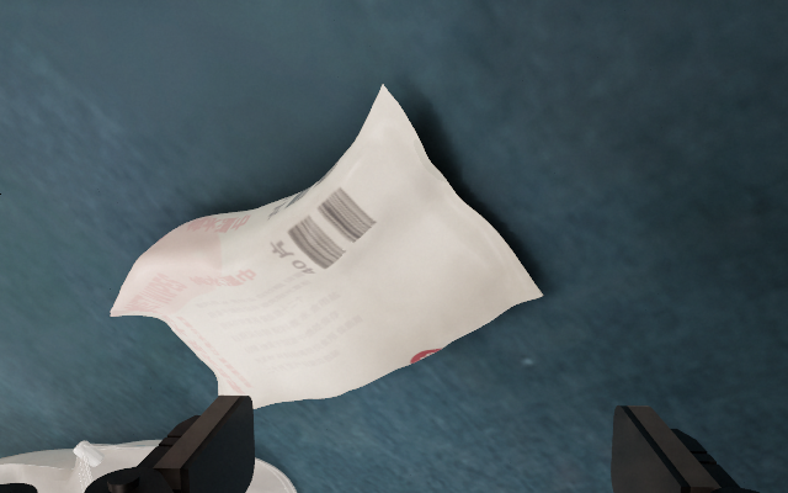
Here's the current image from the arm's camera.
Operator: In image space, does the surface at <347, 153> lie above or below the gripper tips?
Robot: Above
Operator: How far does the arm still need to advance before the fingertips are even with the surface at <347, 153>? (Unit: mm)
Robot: 42 millimetres
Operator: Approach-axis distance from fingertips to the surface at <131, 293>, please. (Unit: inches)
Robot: 3.4 inches
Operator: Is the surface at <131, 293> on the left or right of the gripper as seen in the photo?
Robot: Left
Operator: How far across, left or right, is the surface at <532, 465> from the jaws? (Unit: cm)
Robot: Right: 4.6 centimetres
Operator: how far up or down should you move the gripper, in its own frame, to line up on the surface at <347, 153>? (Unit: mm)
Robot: Up: 67 millimetres
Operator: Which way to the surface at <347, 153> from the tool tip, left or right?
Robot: Left
